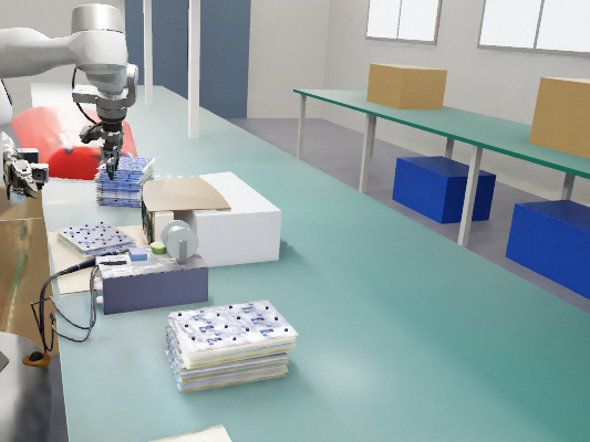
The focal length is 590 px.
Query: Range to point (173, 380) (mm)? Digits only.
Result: 896
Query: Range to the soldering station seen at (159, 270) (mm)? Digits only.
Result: 1104
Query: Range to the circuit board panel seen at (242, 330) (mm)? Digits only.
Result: 892
